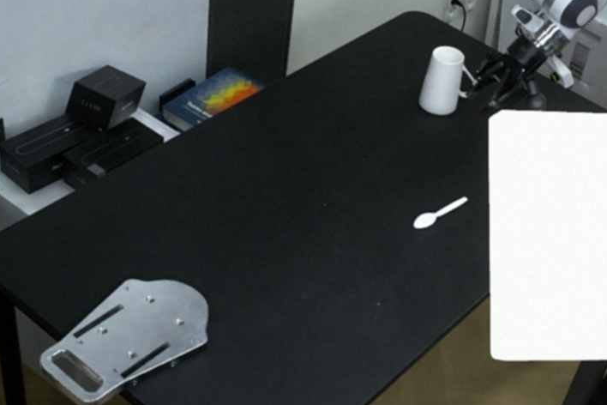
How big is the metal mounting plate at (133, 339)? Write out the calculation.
Real size ≈ 28.9 cm
Opposite edges: (47, 378), (202, 296)
Size in pixels = √((202 - 47)² + (378 - 296)²) = 175 px
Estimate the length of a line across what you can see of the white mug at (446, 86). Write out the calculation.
Real size ≈ 14.5 cm
Opposite edges: (438, 114), (458, 50)
Size in pixels = √((458 - 438)² + (114 - 50)²) = 67 px
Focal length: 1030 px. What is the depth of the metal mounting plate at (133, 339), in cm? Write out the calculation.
Distance from the camera = focal length × real size / size in pixels = 1030 × 28.9 / 175 = 170.1 cm
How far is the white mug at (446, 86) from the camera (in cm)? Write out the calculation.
Distance from the camera = focal length × real size / size in pixels = 1030 × 14.5 / 67 = 222.9 cm
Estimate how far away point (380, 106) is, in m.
2.255
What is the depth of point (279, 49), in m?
2.925
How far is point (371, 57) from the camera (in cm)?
239.3
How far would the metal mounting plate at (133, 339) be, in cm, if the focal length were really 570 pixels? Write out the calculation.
Distance from the camera = focal length × real size / size in pixels = 570 × 28.9 / 175 = 94.1 cm
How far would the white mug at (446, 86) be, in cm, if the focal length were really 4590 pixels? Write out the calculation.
Distance from the camera = focal length × real size / size in pixels = 4590 × 14.5 / 67 = 993.4 cm
